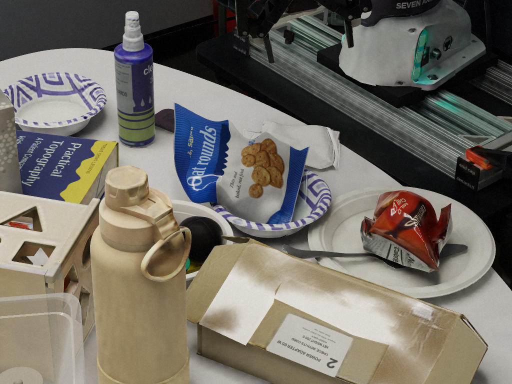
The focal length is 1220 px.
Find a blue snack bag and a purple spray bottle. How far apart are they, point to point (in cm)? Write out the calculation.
Blue snack bag: at (253, 166), depth ≈ 149.8 cm
Purple spray bottle: at (135, 81), depth ≈ 160.3 cm
Difference in the image plane ≈ 19.3 cm
Depth difference = 160.3 - 149.8 = 10.5 cm
Total distance = √(difference in the image plane² + depth difference²) = √(19.3² + 10.5²) = 22.0 cm
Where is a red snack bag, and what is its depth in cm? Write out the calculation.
Pixel: (399, 239)
Edge pixels: (364, 216), (447, 240)
Size in the image = √((447 - 364)² + (240 - 216)²) = 86 px
Actual size ≈ 10.3 cm
Distance from the camera = focal length × actual size / size in the image = 1220 × 10.3 / 86 = 146.1 cm
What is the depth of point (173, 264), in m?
1.144
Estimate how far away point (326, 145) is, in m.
1.658
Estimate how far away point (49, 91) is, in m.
1.754
